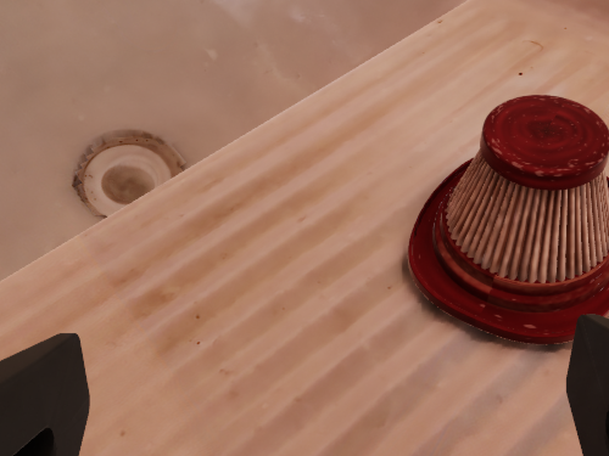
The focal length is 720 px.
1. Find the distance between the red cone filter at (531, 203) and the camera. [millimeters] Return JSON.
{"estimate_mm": 267}
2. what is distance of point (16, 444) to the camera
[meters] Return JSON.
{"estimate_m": 0.087}
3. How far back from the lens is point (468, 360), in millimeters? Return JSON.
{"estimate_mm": 283}
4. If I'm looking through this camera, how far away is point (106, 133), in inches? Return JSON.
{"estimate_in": 20.5}
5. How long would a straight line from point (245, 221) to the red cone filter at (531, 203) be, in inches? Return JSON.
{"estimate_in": 5.3}
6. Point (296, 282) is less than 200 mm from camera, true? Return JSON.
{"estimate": false}
